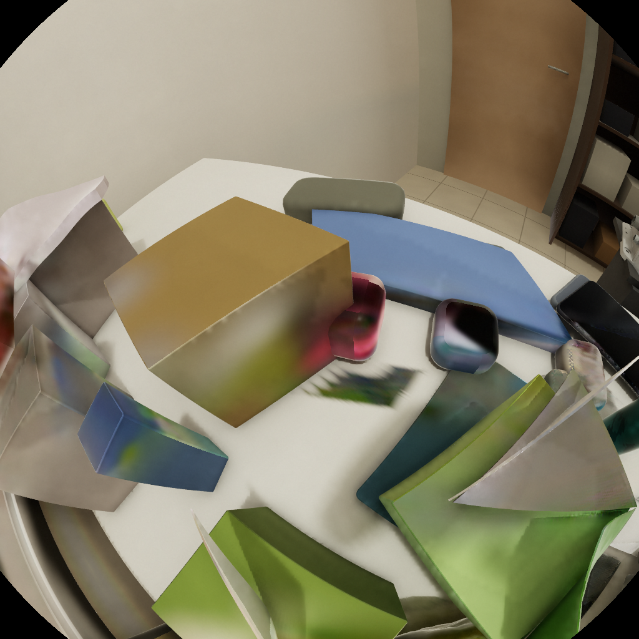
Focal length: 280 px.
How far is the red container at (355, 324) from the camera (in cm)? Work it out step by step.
Actual size: about 7.0 cm
Endpoints: (347, 358), (368, 274)
Apparent size = sqrt((368 - 347)^2 + (358 - 274)^2) = 87 px
Depth = focal length * actual size / apparent size = 280 * 7.0 / 87 = 22.5 cm
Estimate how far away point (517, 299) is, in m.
0.222
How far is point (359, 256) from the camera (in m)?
0.279
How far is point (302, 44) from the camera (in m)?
0.670
